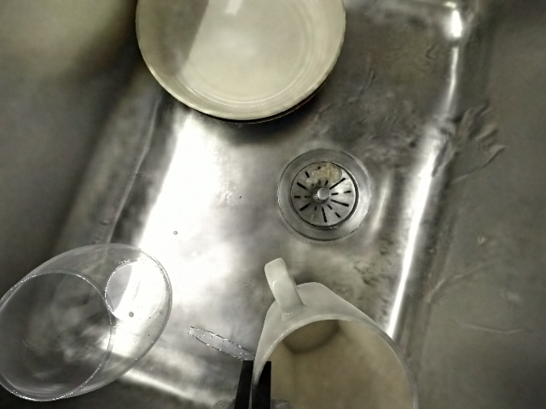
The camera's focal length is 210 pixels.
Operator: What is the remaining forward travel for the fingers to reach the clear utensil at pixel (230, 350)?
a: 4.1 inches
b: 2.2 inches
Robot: a: 4.1 inches
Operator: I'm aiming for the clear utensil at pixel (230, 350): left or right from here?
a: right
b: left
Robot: b: left
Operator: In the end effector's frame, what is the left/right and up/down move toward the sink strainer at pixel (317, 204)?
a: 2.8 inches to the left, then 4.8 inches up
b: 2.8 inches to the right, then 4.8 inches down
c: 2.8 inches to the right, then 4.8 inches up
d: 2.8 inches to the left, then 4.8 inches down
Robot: c: 2.8 inches to the right, then 4.8 inches up
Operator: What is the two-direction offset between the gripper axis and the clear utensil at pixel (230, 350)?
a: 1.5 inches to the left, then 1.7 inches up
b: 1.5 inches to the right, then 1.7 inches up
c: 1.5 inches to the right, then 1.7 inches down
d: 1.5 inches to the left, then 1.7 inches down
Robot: d: 1.5 inches to the left, then 1.7 inches down
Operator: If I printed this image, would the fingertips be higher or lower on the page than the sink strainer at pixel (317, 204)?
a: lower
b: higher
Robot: a: lower
